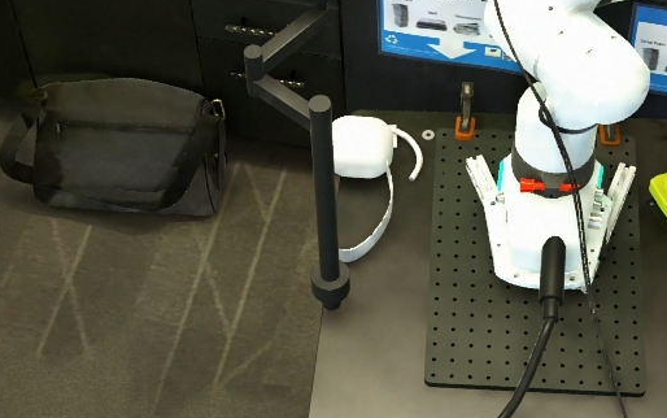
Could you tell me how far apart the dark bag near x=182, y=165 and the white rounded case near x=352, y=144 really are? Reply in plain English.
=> 99 cm
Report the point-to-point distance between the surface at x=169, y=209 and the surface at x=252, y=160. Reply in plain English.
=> 23 cm
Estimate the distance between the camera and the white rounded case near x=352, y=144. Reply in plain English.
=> 237 cm or so.
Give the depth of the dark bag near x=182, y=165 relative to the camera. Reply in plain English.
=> 330 cm.
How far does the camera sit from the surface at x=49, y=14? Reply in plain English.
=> The camera is 328 cm from the surface at x=49, y=14.
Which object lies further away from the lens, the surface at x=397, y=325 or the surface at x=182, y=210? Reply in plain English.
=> I'd go with the surface at x=182, y=210.
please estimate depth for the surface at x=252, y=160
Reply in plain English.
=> About 354 cm from the camera.
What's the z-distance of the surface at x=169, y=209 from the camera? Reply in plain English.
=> Estimated at 343 cm.
